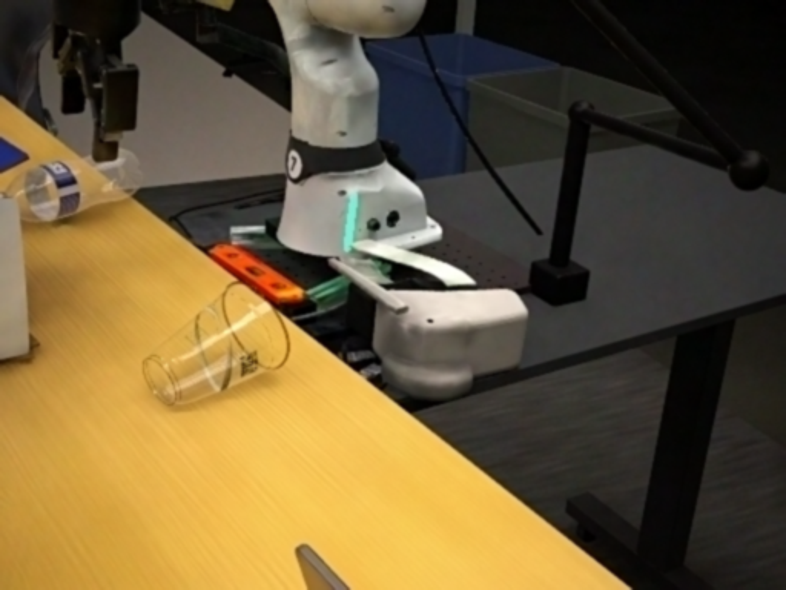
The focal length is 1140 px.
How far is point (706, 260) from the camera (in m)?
1.730
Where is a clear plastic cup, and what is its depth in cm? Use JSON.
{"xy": [234, 351], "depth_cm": 98.8}
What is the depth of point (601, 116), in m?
1.405
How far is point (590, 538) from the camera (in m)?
2.553
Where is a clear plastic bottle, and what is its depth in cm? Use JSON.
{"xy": [69, 194], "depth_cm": 134.3}
